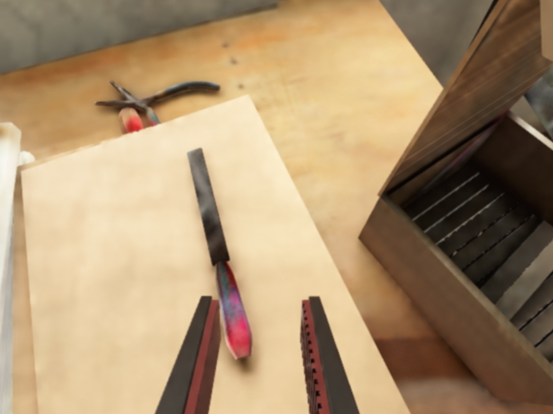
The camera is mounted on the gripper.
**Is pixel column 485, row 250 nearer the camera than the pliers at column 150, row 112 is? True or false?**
true

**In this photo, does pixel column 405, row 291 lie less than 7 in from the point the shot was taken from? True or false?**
false

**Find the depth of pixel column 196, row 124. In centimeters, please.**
The camera is 29.2 cm from pixel column 196, row 124.

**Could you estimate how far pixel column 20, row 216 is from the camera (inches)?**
10.3 in.

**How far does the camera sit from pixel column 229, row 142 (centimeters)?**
28.3 cm or so.

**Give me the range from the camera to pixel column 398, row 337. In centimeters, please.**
Depth: 29.4 cm.

